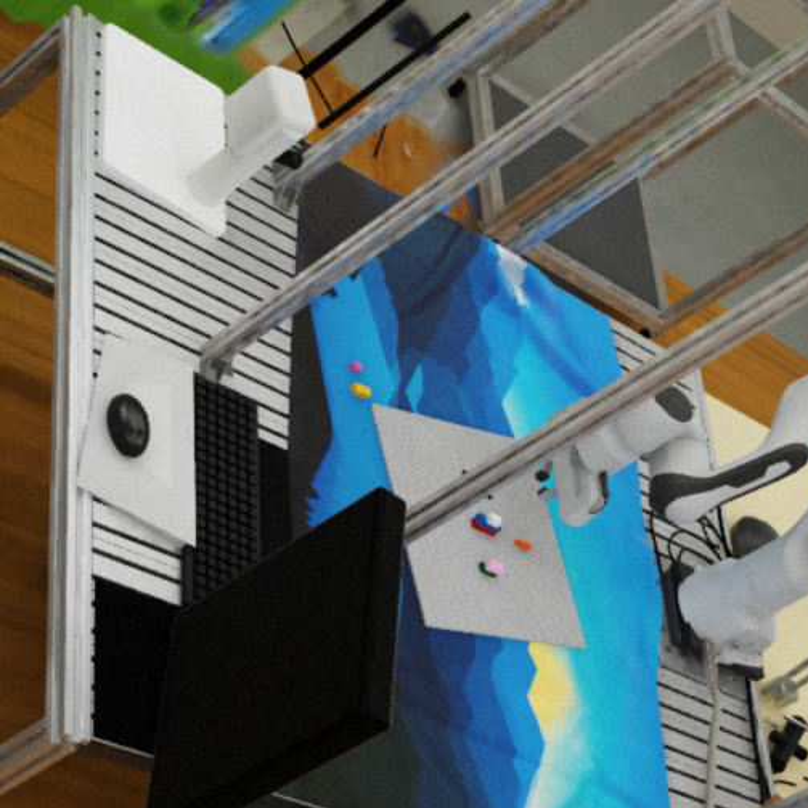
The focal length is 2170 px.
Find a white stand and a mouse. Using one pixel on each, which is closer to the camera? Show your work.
White stand: pixel (155, 132), depth ≈ 327.5 cm
Mouse: pixel (127, 420), depth ≈ 290.4 cm
Comparison: 290.4 < 327.5
Answer: mouse
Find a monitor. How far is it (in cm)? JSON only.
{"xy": [249, 662], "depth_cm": 265.9}
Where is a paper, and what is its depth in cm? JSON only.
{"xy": [167, 506], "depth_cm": 292.1}
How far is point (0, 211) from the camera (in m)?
4.09
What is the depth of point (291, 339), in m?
3.33
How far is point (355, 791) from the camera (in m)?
2.98
